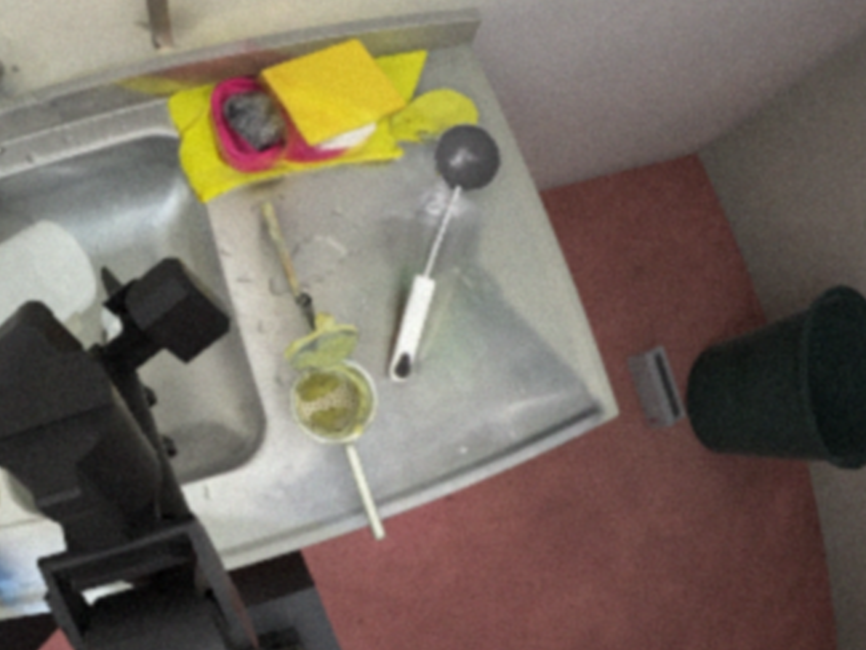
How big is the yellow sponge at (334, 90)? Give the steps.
Physical size ≈ 12.5 cm
Edge pixels: (284, 109), (383, 72)
Apparent size = sqrt((383 - 284)^2 + (109 - 72)^2) = 106 px
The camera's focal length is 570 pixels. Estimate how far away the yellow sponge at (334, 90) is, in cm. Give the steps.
Distance = focal length * physical size / apparent size = 570 * 12.5 / 106 = 67.2 cm
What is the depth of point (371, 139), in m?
0.710
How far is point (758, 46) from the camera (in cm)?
116.3
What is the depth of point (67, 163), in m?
0.647
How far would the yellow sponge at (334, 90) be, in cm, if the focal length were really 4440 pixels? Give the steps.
Distance = focal length * physical size / apparent size = 4440 * 12.5 / 106 = 523.6 cm
